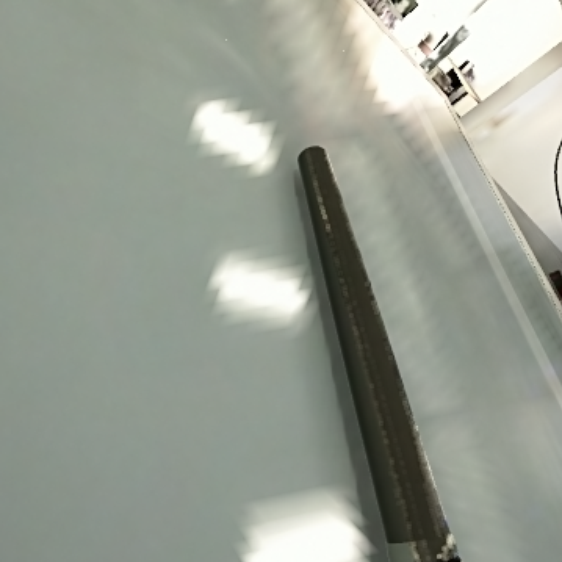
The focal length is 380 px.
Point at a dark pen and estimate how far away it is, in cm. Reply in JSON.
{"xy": [395, 500], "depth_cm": 5.8}
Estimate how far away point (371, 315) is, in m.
0.072
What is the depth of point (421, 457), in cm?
6.1
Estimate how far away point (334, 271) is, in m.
0.078
